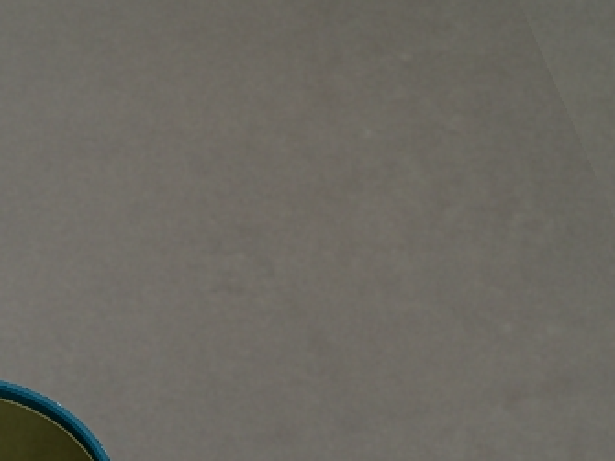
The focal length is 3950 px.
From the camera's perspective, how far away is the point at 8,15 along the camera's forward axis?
1.269 metres

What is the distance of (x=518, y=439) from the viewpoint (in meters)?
1.168

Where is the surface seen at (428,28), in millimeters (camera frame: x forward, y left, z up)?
(1280, -39, 65)

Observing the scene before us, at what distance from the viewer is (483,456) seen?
116.3cm

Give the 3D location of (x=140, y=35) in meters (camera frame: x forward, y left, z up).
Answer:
(1.267, 0.054, 0.062)

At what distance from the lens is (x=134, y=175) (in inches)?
48.28

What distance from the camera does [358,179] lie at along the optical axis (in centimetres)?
123.3

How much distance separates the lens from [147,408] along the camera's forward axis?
1.164 metres

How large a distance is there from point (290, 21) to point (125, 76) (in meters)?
0.060

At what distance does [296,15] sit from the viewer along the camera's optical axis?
50.36 inches

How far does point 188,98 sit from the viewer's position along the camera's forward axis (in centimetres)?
125.0

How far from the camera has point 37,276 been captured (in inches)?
47.06

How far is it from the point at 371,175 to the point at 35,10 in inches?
4.95

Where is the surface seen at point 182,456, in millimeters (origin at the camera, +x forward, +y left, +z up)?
(1153, 36, -66)
